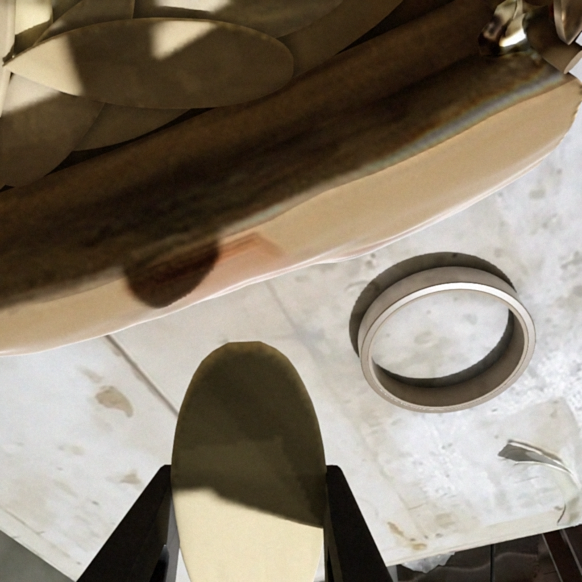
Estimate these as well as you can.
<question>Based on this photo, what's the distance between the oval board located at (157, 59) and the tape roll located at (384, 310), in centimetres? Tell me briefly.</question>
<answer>Roughly 15.9 cm.</answer>
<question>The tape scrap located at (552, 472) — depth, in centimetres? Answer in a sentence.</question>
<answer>The tape scrap located at (552, 472) sits about 35.7 cm away.</answer>
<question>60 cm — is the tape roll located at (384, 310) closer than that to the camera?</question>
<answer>yes</answer>
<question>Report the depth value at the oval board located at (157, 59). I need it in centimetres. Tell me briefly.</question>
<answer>Estimated at 18.8 cm.</answer>
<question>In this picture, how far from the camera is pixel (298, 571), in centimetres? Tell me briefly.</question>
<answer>Roughly 11.7 cm from the viewpoint.</answer>
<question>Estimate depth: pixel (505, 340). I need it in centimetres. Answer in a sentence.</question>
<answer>Pixel (505, 340) sits about 29.6 cm away.</answer>
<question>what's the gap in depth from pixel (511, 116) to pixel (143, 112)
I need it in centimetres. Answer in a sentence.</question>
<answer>Depth difference is 8.9 cm.</answer>
